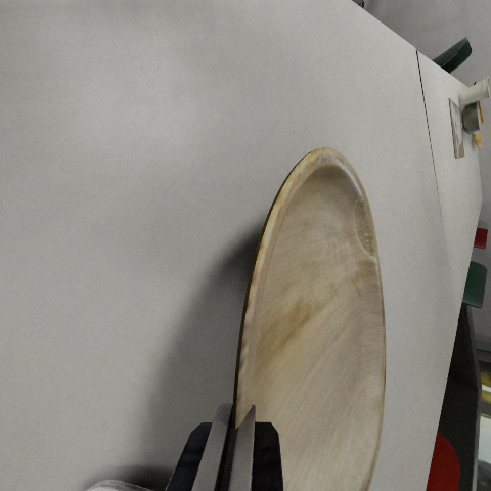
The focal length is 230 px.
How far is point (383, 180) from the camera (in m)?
0.333
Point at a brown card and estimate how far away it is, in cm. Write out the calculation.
Pixel: (456, 114)
Opposite edges: (454, 102), (459, 157)
Apparent size = sqrt((459 - 454)^2 + (157 - 102)^2) = 55 px
Real size ≈ 21.0 cm
Distance from the camera = focal length * real size / apparent size = 230 * 21.0 / 55 = 87.8 cm
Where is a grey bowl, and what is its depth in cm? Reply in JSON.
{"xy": [474, 125], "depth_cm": 101.5}
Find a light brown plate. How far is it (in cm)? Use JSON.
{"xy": [296, 312], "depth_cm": 14.8}
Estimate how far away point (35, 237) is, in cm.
8.6
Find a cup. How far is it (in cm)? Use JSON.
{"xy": [480, 90], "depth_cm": 93.7}
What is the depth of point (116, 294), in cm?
10.2
